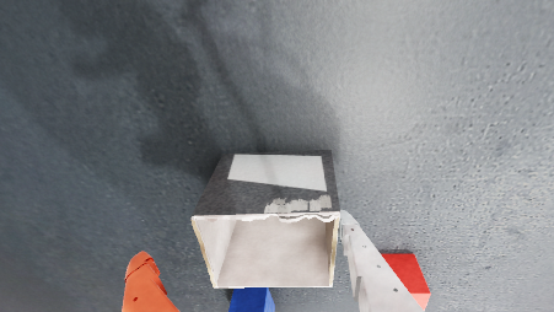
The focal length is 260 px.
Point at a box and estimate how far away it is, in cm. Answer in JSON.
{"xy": [243, 237], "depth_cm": 15.2}
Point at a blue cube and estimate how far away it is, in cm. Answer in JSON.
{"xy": [259, 304], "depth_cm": 19.6}
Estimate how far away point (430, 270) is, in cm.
19.9
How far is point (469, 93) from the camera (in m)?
0.129
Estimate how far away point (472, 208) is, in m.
0.167
